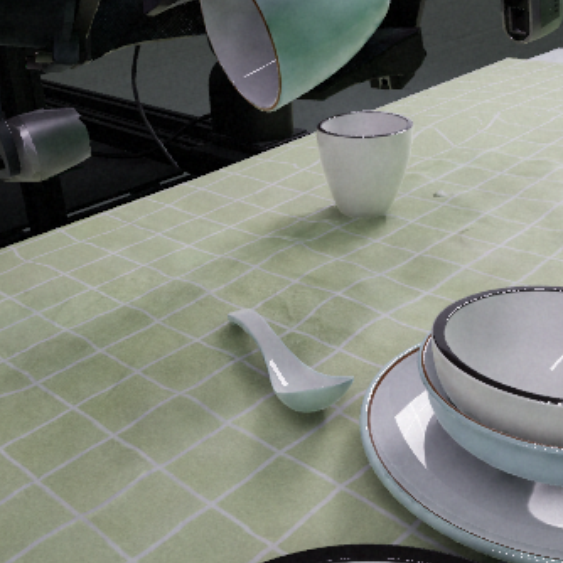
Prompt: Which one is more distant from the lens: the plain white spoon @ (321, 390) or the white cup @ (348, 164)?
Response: The white cup.

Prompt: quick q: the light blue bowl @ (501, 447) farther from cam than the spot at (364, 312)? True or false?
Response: False.

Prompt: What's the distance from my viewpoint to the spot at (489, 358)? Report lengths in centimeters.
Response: 40.0 centimetres.

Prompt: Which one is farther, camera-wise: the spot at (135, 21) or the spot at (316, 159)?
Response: The spot at (316, 159).

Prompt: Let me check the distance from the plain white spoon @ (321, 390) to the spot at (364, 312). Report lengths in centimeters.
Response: 13.2 centimetres.

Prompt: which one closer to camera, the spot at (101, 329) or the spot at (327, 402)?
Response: The spot at (327, 402).

